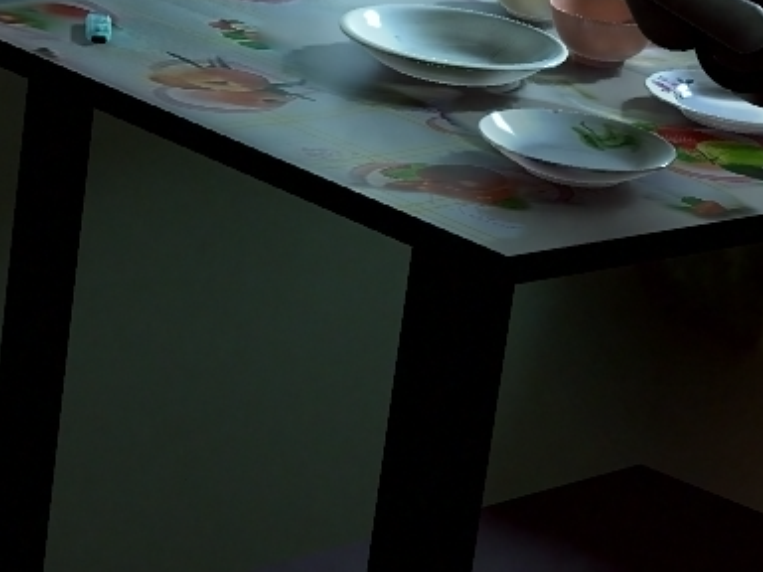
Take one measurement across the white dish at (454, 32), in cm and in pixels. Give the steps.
Physical size ≈ 19.9 cm
Edges: (342, 30), (562, 61)
Size in the image = √((562 − 342)² + (61 − 30)²) = 222 px
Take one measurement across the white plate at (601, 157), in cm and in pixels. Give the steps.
Physical size ≈ 15.4 cm
Edges: (480, 133), (669, 164)
Size in the image = √((669 − 480)² + (164 − 133)²) = 192 px
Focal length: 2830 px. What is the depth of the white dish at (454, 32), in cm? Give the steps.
Distance = focal length × physical size / size in the image = 2830 × 19.9 / 222 = 253.7 cm
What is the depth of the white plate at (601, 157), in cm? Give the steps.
Distance = focal length × physical size / size in the image = 2830 × 15.4 / 192 = 227.0 cm
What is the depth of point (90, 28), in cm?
256.4
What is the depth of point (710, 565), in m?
3.54
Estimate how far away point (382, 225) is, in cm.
220.4
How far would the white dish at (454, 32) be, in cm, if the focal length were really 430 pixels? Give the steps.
Distance = focal length × physical size / size in the image = 430 × 19.9 / 222 = 38.5 cm
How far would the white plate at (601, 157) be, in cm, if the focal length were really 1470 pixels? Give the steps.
Distance = focal length × physical size / size in the image = 1470 × 15.4 / 192 = 117.9 cm
